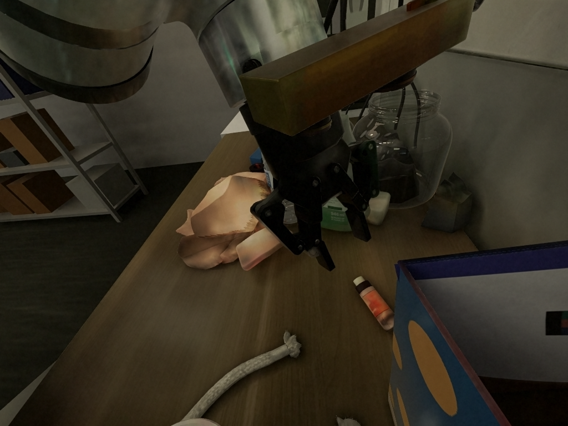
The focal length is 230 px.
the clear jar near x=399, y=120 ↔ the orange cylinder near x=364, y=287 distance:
272 mm
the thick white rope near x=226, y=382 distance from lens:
254 mm
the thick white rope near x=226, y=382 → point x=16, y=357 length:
1547 mm
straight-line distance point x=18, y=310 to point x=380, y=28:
2078 mm
